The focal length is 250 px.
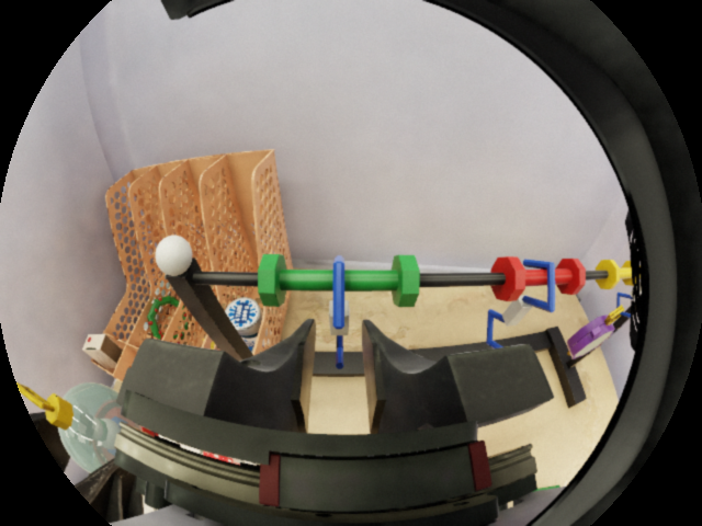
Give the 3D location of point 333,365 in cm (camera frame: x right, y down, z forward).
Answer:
(-2.7, 16.1, 36.2)

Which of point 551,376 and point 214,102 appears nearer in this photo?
point 214,102

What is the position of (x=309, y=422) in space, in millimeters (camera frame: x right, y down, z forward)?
(-61, 237, 307)

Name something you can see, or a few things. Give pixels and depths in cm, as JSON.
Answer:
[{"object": "hanging rack", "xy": [199, 299], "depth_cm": 11.3}, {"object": "compartment organizer", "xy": [202, 199], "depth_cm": 27.6}, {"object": "wreath", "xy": [155, 330], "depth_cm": 32.3}, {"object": "purple octagonal ornament", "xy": [606, 328], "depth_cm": 19.8}, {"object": "hook", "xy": [341, 315], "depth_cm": 10.3}]

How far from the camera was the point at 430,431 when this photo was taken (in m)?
0.026

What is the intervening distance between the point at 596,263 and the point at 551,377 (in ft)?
1.307

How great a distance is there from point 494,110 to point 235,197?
460 mm

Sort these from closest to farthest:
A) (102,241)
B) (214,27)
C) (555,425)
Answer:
(214,27)
(555,425)
(102,241)

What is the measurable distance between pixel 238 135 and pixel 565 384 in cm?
77.3

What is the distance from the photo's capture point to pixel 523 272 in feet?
0.346

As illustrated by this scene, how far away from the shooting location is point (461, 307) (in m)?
0.467

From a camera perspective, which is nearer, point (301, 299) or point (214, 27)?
point (214, 27)

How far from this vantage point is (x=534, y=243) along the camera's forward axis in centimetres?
49.2

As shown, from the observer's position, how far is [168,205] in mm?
292

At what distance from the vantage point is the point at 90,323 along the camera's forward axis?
0.869ft

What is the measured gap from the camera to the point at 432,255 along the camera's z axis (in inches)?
21.28

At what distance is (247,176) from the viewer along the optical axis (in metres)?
0.348

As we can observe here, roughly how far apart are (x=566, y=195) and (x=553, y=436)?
50.0 centimetres
